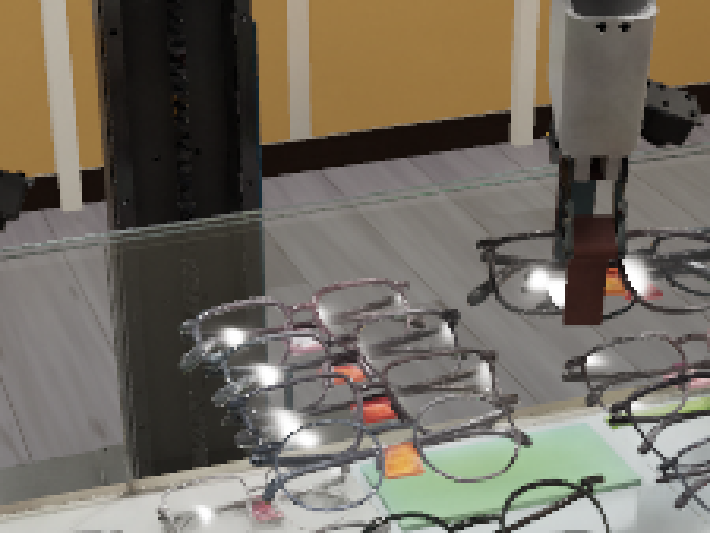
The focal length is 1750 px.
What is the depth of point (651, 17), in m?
0.833
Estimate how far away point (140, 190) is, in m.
1.649
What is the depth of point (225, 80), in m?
1.624
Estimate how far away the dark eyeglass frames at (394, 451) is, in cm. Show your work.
Real span ≈ 13.1 cm
Edges: (275, 477), (517, 426)
Span in the image = √((517 - 275)² + (477 - 426)²) = 247 px
Depth = focal length × real span / span in the image = 1750 × 13.1 / 247 = 92.8 cm
